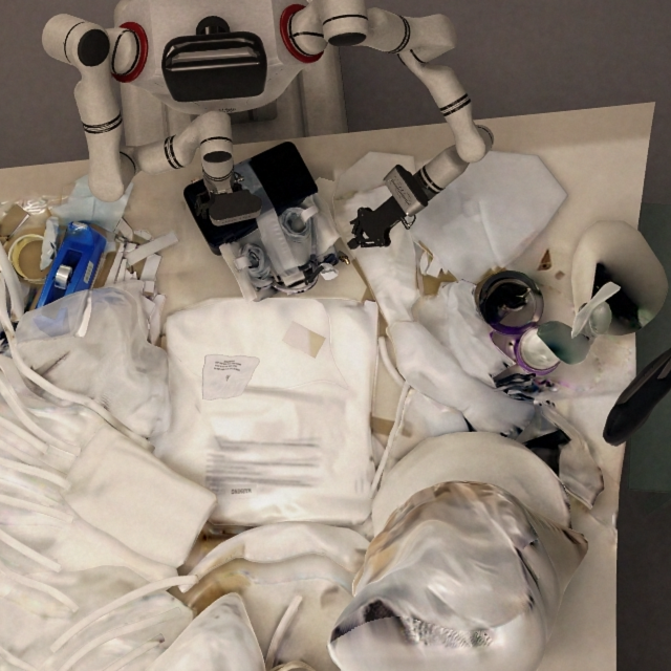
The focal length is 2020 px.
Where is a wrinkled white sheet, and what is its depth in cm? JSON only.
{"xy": [440, 314], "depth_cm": 397.4}
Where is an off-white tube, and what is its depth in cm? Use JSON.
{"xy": [29, 554], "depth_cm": 384.0}
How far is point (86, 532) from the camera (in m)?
3.862
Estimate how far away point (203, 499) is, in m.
3.854
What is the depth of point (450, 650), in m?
3.378
